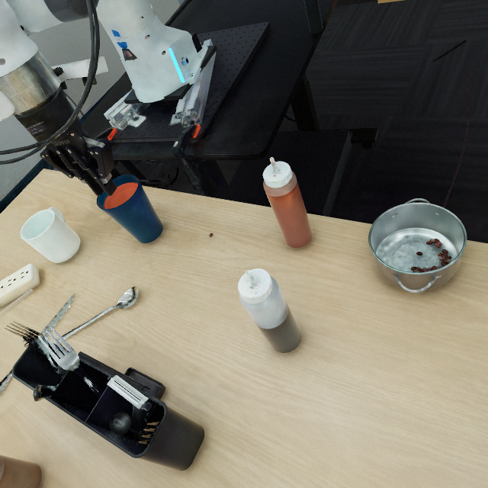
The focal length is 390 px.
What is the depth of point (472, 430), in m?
0.422
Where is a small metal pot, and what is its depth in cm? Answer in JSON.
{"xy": [399, 222], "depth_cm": 58.3}
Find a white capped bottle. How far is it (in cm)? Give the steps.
Location: (286, 212)
Edges: (275, 216), (304, 206)
Apparent size = √((304 − 275)² + (216 − 206)²) = 31 px
Physical size ≈ 4.6 cm
Depth = focal length × physical size / apparent size = 390 × 4.6 / 31 = 57.9 cm
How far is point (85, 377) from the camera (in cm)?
51.3
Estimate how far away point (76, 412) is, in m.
0.488
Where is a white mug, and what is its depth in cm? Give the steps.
Location: (55, 247)
Edges: (32, 216), (72, 256)
Apparent size = √((72 − 32)² + (256 − 216)²) = 57 px
Physical size ≈ 11.4 cm
Depth = focal length × physical size / apparent size = 390 × 11.4 / 57 = 78.0 cm
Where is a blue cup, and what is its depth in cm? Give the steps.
Location: (147, 223)
Edges: (120, 224), (147, 195)
Apparent size = √((147 − 120)² + (224 − 195)²) = 40 px
Physical size ≈ 7.2 cm
Depth = focal length × physical size / apparent size = 390 × 7.2 / 40 = 70.2 cm
